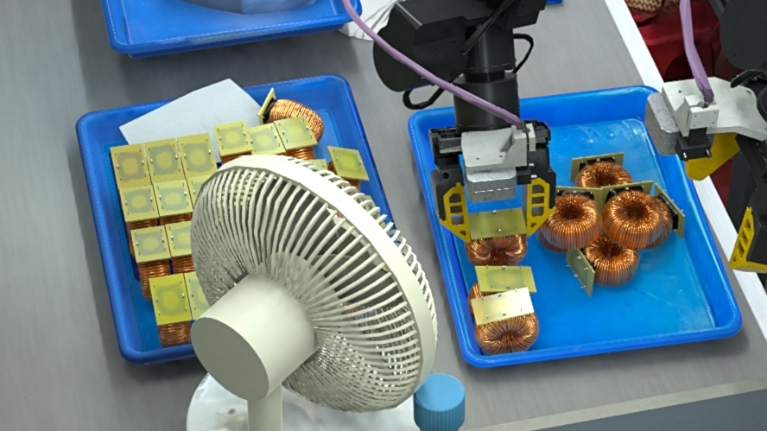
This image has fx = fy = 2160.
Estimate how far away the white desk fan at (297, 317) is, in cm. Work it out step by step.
Physical size ≈ 18.0 cm
Edges: (200, 315), (436, 320)
Size in the image = √((436 − 200)² + (320 − 315)²) = 236 px
Distance from the camera = focal length × physical size / size in the image = 2160 × 18.0 / 236 = 164.7 cm
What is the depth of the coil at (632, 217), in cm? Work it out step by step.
Physical size ≈ 6.1 cm
Edges: (628, 183), (637, 247)
Size in the image = √((637 − 628)² + (247 − 183)²) = 65 px
Distance from the camera = focal length × physical size / size in the image = 2160 × 6.1 / 65 = 202.7 cm
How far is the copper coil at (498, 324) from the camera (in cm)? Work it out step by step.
Physical size ≈ 5.5 cm
Edges: (474, 330), (536, 316)
Size in the image = √((536 − 474)² + (330 − 316)²) = 64 px
Distance from the camera = focal length × physical size / size in the image = 2160 × 5.5 / 64 = 185.6 cm
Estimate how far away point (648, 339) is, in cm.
188.0
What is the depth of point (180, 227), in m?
1.93
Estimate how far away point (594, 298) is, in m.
1.95
